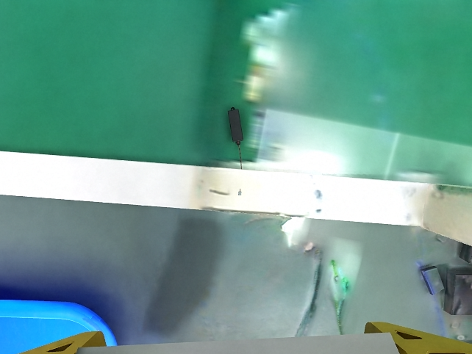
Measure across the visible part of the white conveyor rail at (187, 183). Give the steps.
Real span ≈ 3.9 cm
Edge pixels: (186, 208), (189, 165)
Span in pixels = √((189 − 186)² + (208 − 165)²) = 43 px
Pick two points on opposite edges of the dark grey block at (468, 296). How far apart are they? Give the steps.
Real span ≈ 4.0 cm
Edge pixels: (468, 271), (468, 315)
Span in pixels = 315 − 271 = 44 px
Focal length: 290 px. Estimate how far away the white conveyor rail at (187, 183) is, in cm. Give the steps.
Distance from the camera = focal length × real span ÷ span in pixels = 290 × 3.9 ÷ 43 = 26.3 cm
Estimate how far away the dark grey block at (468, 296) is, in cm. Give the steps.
Distance from the camera = focal length × real span ÷ span in pixels = 290 × 4.0 ÷ 44 = 26.4 cm
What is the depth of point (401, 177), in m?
0.258
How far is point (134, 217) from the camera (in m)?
0.265
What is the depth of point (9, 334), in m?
0.284
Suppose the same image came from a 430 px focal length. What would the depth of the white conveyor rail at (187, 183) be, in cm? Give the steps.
Distance from the camera = focal length × real span ÷ span in pixels = 430 × 3.9 ÷ 43 = 39.0 cm
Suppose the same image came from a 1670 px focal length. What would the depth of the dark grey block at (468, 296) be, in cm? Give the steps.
Distance from the camera = focal length × real span ÷ span in pixels = 1670 × 4.0 ÷ 44 = 151.8 cm
